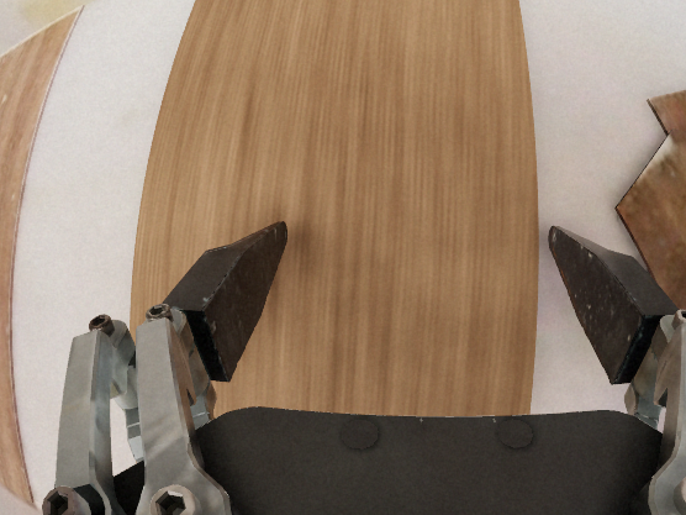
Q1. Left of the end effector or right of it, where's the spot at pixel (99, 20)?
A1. left

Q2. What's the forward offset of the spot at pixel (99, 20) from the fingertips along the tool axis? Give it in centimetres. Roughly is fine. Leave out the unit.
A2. 9

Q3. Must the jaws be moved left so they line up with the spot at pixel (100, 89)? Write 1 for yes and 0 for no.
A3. 1

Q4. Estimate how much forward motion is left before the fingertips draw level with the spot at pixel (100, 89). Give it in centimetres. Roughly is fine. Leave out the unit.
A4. 5

